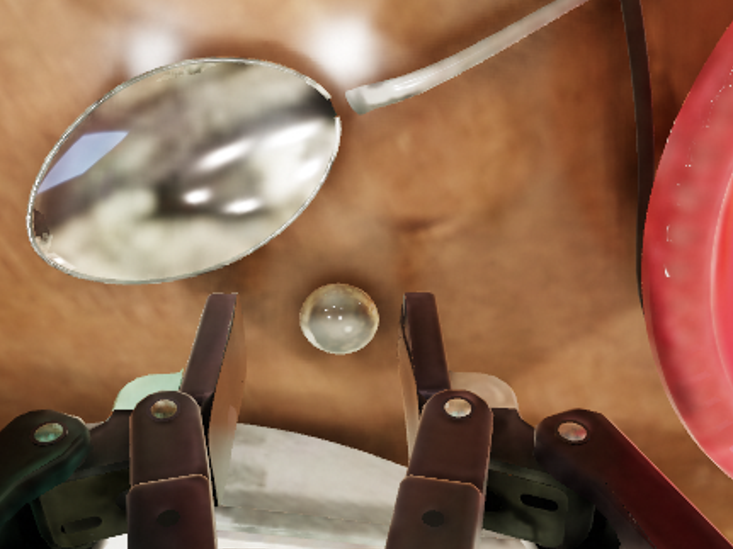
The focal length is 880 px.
How far off is the silver spoon at column 206, row 192 from whoever took this picture?
190 millimeters
At what distance from the camera does the small glass bead at column 335, row 313 appear?
202 millimeters
What depth does the camera see point column 308, row 5 at?
176 millimeters
Need depth of point column 635, row 332 from the camera.
215 millimeters
Estimate how far from the lens point column 577, row 189 is.
196 millimeters
Distance between the small glass bead at column 335, row 313 and the silver spoon at column 206, row 192 please
40 millimeters
